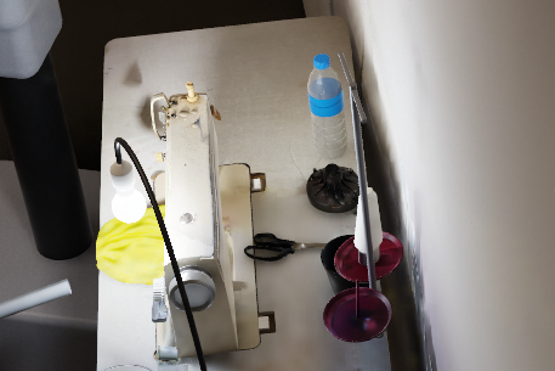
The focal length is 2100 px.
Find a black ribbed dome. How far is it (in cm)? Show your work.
Pixel: (326, 181)
Edge pixels: (333, 162), (333, 212)
Size in pixels = 212 − 162 = 50 px
True size ≈ 9.4 cm
Distance = focal length × true size ÷ size in pixels = 2100 × 9.4 ÷ 50 = 394.8 cm
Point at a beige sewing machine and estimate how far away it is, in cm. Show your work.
Pixel: (214, 245)
Edge pixels: (178, 93), (255, 347)
Size in pixels = √((255 − 178)² + (347 − 93)²) = 265 px
True size ≈ 49.4 cm
Distance = focal length × true size ÷ size in pixels = 2100 × 49.4 ÷ 265 = 391.5 cm
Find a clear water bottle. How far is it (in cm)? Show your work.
Pixel: (327, 96)
Edge pixels: (310, 114), (343, 110)
Size in pixels = √((343 − 310)² + (114 − 110)²) = 33 px
True size ≈ 6.1 cm
Distance = focal length × true size ÷ size in pixels = 2100 × 6.1 ÷ 33 = 388.2 cm
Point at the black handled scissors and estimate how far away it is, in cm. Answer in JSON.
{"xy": [284, 247], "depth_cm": 385.1}
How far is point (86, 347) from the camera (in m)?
4.541
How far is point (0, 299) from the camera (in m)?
4.566
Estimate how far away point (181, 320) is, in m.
3.633
